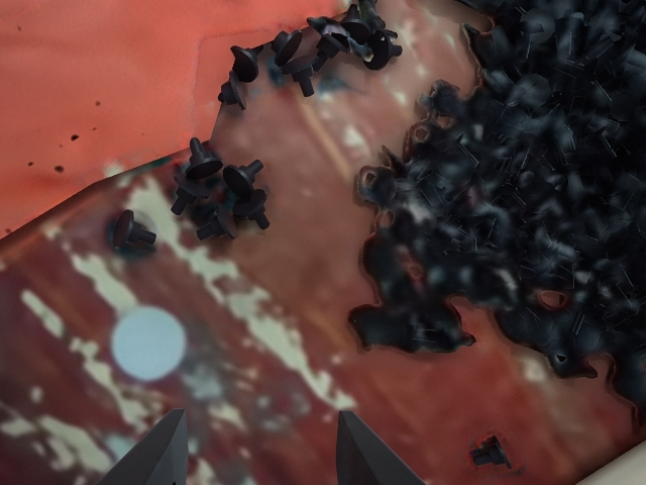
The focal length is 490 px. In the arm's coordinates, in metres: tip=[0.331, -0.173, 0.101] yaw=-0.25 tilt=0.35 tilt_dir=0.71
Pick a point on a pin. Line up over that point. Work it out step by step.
Pin: at (203, 167)
Going straight down, the gripper lands at: (219, 332)
Error right in the picture ≈ -0.007 m
Error up in the picture ≈ 0.062 m
Picture right, in the arm's axes = (cos(yaw), sin(yaw)) = (cos(-0.25), sin(-0.25)) = (0.969, -0.247)
Picture up, in the arm's axes = (-sin(yaw), cos(yaw)) = (0.247, 0.969)
Move = error right * picture right + error up * picture up = -0.007 * (0.969, -0.247) + 0.062 * (0.247, 0.969) = (0.009, 0.062) m
Target = tip + move = (0.331, -0.173) + (0.009, 0.062) = (0.340, -0.111) m
Length of the move = sqrt(0.009^2 + 0.062^2) = 0.063 m
Lined up to begin with (within 0.02 m)? 0.063 >= 0.02, so no
